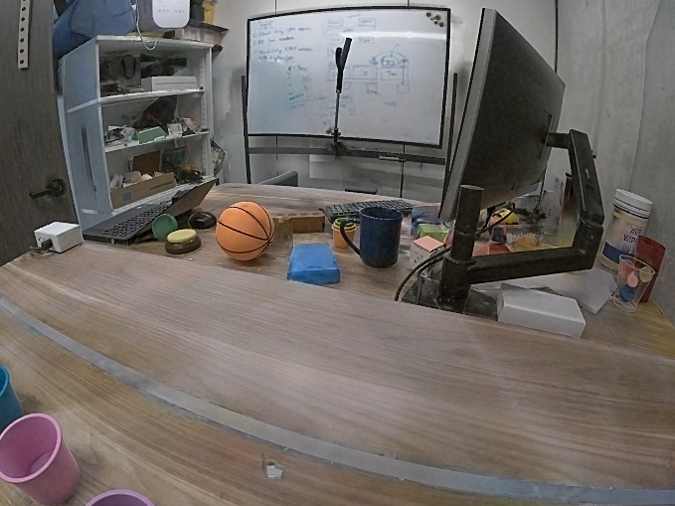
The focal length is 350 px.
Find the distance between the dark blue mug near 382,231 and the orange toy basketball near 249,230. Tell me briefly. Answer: Roughly 24.2 cm.
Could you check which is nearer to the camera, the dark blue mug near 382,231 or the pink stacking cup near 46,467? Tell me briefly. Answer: The pink stacking cup sits closer.
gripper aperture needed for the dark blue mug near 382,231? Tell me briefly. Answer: Probably around 11.5 cm.
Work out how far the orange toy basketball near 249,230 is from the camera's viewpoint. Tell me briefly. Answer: Around 62.8 cm.
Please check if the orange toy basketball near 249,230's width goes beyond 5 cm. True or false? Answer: true
